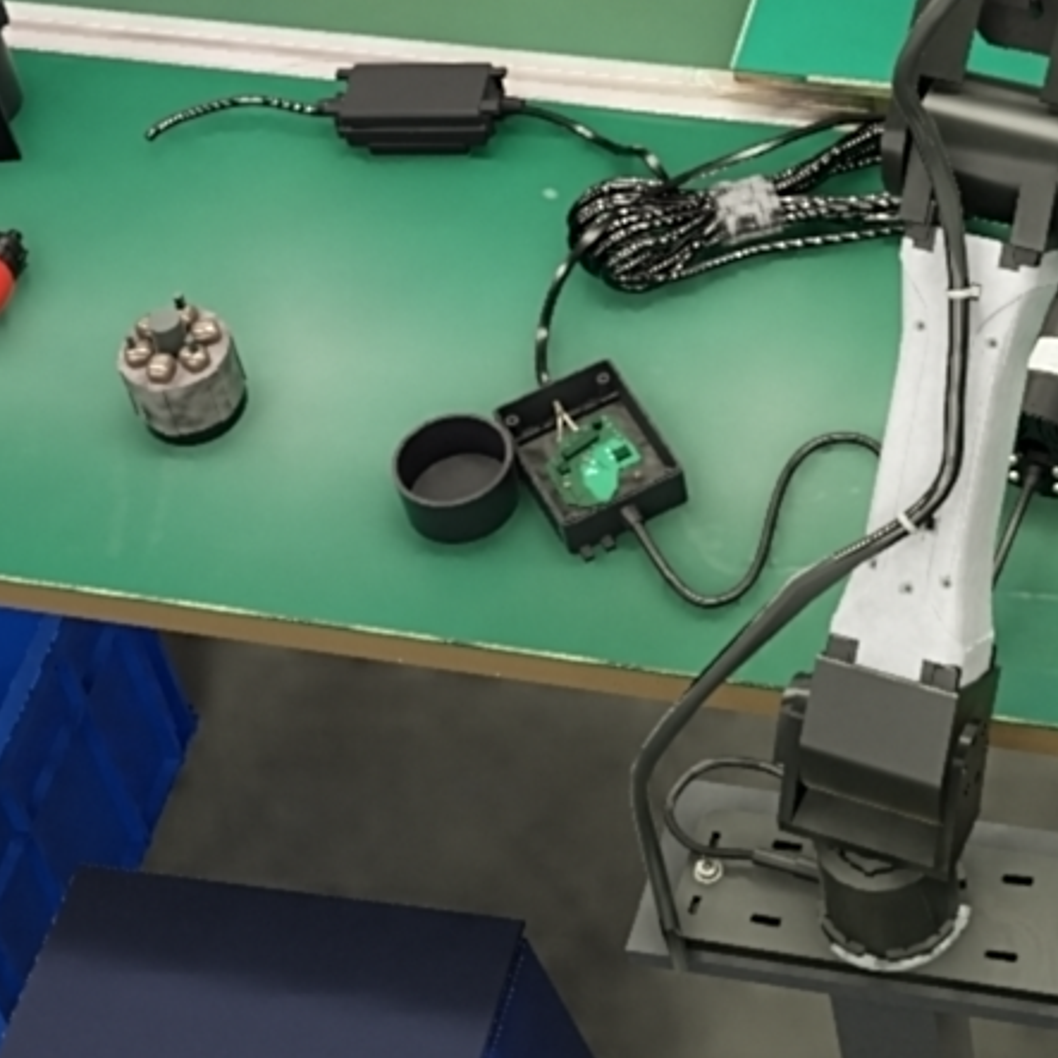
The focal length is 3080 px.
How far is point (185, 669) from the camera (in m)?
2.492
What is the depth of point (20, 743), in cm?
212.8
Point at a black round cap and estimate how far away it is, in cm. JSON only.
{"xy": [454, 462], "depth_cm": 163.6}
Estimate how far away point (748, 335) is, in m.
1.694
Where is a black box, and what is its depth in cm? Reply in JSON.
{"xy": [421, 101], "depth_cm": 179.6}
